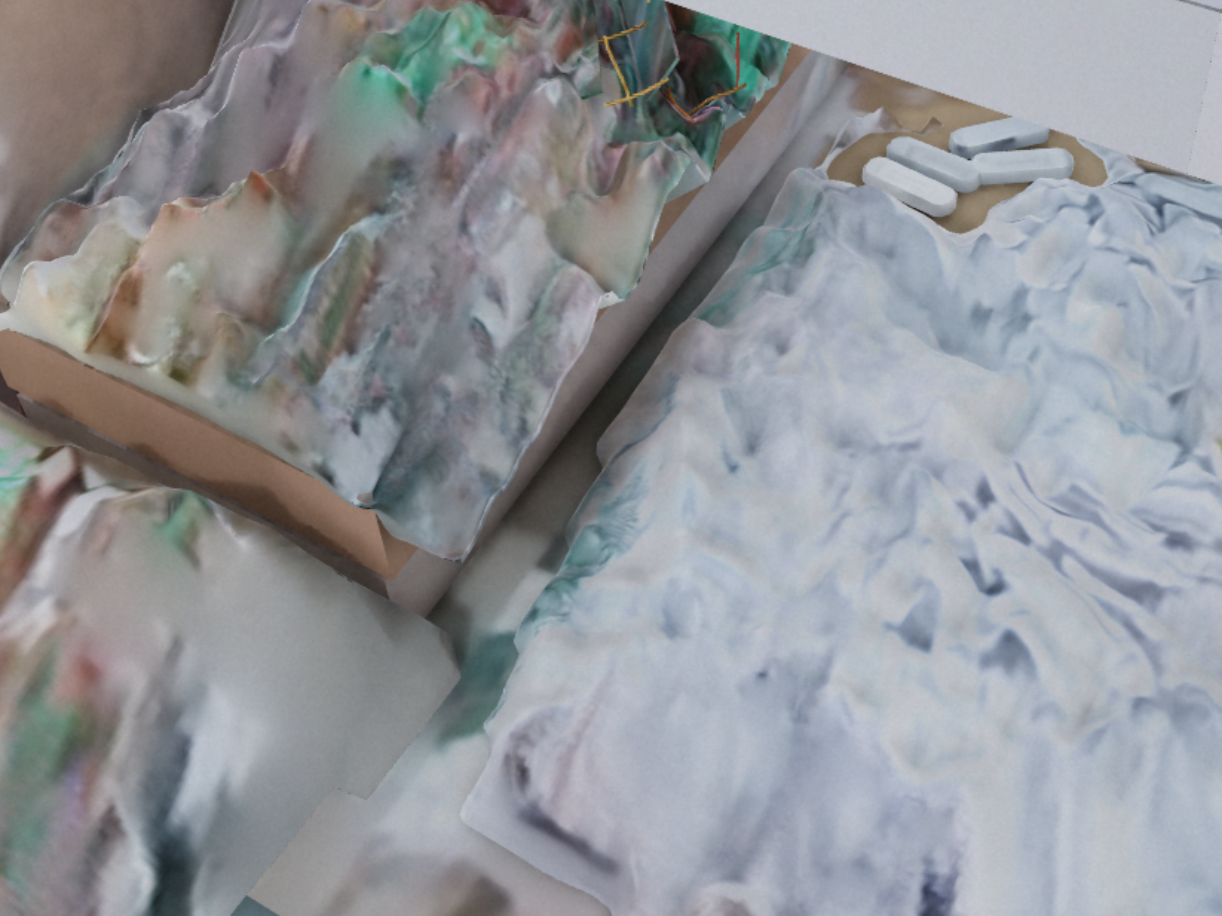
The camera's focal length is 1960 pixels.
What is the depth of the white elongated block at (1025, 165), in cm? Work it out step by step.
Real span ≈ 5.3 cm
Opposite edges: (977, 169), (1073, 162)
Span in the image = √((1073 - 977)² + (169 - 162)²) = 96 px
Distance from the camera = focal length · real span / span in the image = 1960 · 5.3 / 96 = 108.2 cm
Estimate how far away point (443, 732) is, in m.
0.925
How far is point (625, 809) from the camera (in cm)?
85.9
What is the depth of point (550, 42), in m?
0.926
